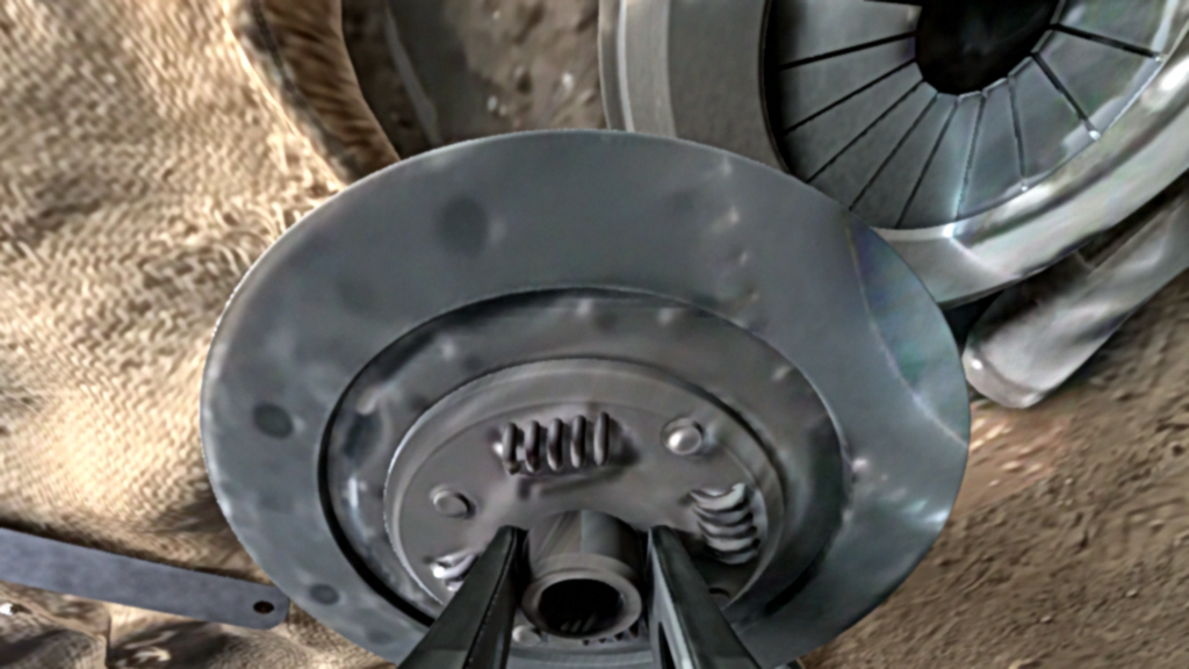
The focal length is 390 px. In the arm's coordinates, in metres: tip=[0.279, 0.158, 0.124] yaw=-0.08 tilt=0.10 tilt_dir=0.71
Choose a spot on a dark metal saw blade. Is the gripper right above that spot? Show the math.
Dark metal saw blade: at (221, 599)
Where the gripper would land: (576, 366)
Offset right in the picture: about -0.176 m
Offset up in the picture: about -0.120 m
Picture right, in the arm's axes = (cos(yaw), sin(yaw)) = (cos(-0.08), sin(-0.08)) = (0.997, -0.080)
Picture up, in the arm's axes = (-sin(yaw), cos(yaw)) = (0.080, 0.997)
Move = offset right * picture right + offset up * picture up = -0.176 * (0.997, -0.080) + (-0.120) * (0.080, 0.997) = (-0.185, -0.106) m
Target = tip + move = (0.279, 0.158) + (-0.185, -0.106) = (0.094, 0.052) m
Distance to move = sqrt((-0.185)^2 + (-0.106)^2) = 0.213 m
Lined up (within 0.02 m)? 0.213 >= 0.02, so no
